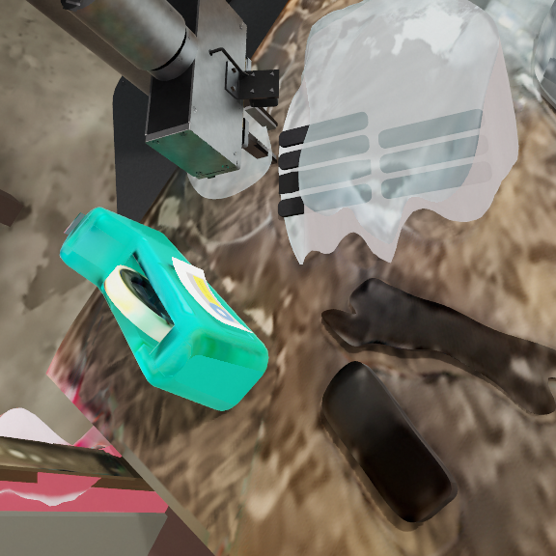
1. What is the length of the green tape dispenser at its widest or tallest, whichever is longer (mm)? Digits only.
211
